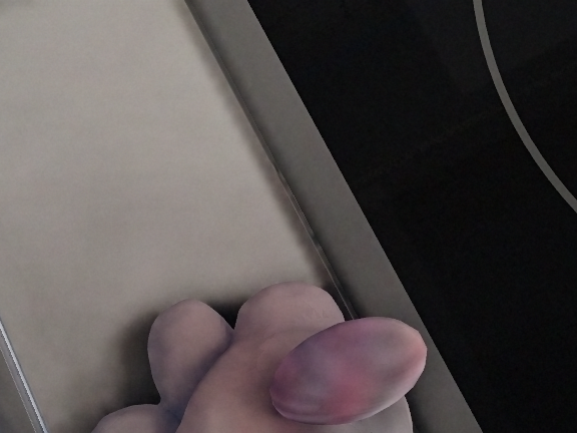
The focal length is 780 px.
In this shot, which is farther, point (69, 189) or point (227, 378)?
point (69, 189)

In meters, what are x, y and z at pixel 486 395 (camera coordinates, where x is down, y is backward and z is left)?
(0.023, -0.099, -0.025)

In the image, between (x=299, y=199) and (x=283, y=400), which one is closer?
(x=283, y=400)

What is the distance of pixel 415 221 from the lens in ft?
0.340

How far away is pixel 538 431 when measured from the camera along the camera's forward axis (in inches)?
3.85

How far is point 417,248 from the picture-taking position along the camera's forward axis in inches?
4.06

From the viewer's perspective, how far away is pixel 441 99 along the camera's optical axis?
10.5 cm

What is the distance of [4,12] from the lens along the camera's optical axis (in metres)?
0.123

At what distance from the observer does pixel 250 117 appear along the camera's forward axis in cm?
11.1

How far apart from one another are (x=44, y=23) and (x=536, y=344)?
87 millimetres

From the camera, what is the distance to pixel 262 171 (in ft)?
0.369

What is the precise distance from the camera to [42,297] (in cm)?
11.6

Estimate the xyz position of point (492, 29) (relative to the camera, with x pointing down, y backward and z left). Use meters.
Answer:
(-0.025, -0.105, -0.027)

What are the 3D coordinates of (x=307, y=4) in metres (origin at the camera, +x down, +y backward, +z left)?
(-0.030, -0.110, -0.003)

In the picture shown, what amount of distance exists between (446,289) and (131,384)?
4.7 centimetres

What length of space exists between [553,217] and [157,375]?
55mm

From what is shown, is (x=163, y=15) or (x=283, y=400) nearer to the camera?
(x=283, y=400)

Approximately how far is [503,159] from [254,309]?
0.038 m

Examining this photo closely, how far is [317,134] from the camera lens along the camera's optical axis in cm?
10.7

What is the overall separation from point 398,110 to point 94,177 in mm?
46
